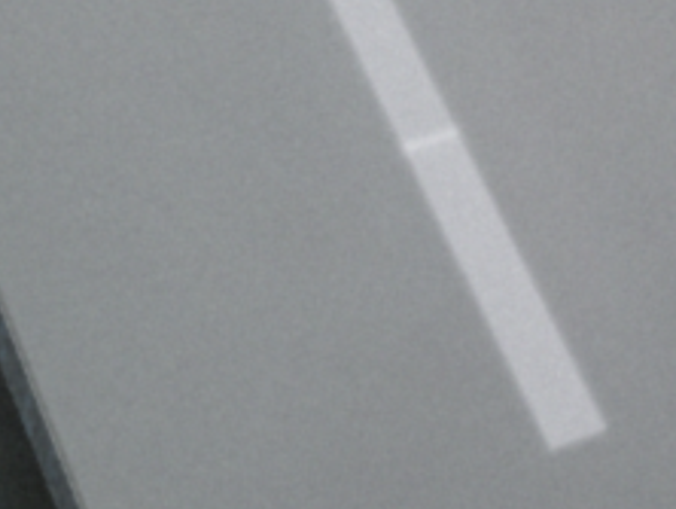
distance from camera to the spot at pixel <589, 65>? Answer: Estimated at 41.6 cm.
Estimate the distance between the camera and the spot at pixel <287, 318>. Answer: Depth: 37.8 cm.
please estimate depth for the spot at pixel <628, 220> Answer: I'd estimate 40.0 cm.
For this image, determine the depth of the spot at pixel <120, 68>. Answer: Estimated at 39.7 cm.
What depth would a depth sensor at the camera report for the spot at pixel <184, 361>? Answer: The depth is 37.1 cm.
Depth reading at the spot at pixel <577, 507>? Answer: 37.0 cm.
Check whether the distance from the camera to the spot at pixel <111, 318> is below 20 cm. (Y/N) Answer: N
